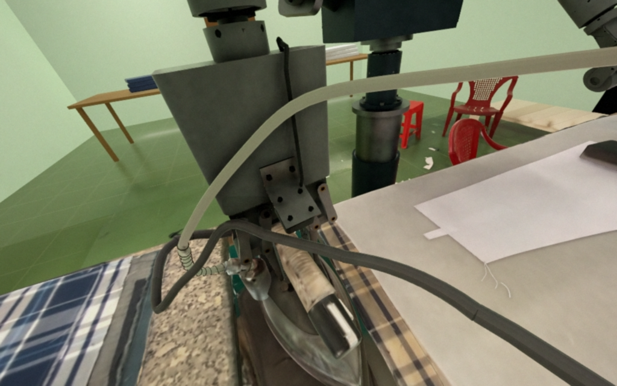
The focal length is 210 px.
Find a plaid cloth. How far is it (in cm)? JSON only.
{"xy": [411, 358], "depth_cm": 24.5}
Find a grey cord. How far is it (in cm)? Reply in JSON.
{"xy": [567, 363], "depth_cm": 6.0}
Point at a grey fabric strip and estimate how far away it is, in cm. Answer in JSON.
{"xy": [115, 334], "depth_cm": 30.3}
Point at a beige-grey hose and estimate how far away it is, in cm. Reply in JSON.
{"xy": [528, 67], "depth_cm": 7.7}
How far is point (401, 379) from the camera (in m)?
0.232
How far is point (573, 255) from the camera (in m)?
0.322
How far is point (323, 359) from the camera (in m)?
0.229
